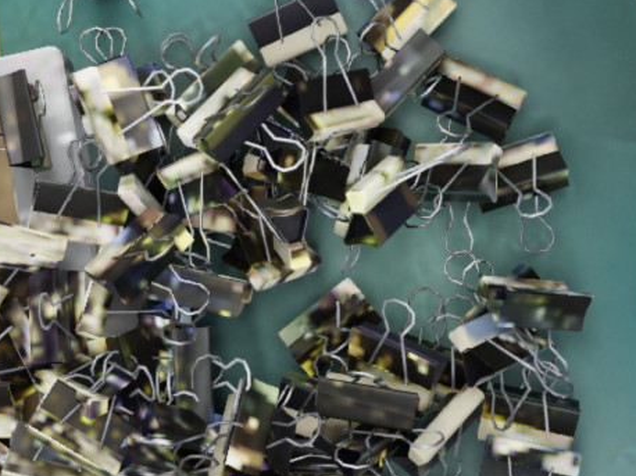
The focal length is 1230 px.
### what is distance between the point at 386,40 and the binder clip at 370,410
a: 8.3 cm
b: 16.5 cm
b

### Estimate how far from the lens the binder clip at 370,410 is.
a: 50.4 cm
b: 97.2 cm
a

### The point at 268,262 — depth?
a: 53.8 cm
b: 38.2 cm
a

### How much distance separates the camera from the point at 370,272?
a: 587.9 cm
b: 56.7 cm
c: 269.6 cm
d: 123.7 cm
b

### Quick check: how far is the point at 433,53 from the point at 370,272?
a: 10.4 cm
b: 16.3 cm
a

